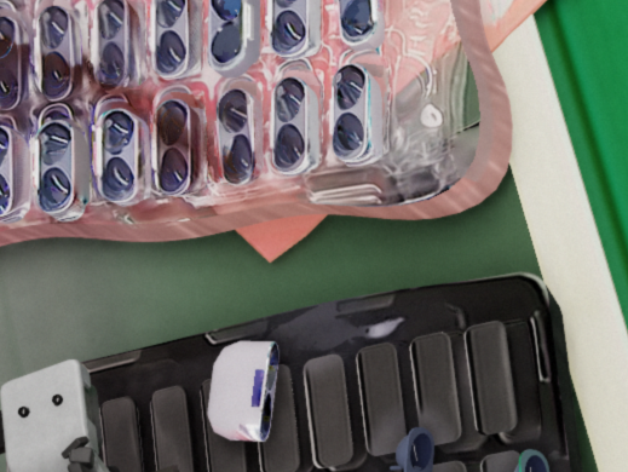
* **the point at (x=396, y=237) observed depth:** 1.64 m.
* **the point at (x=148, y=16) depth:** 1.68 m.
* **the point at (x=350, y=96) depth:** 1.61 m.
* **est. distance the point at (x=350, y=96) to the point at (x=435, y=231):** 0.09 m.
* **the point at (x=343, y=223) observed depth:** 1.65 m.
* **depth of the point at (x=7, y=340):** 1.71 m.
* **the point at (x=435, y=231) depth estimate:** 1.63 m.
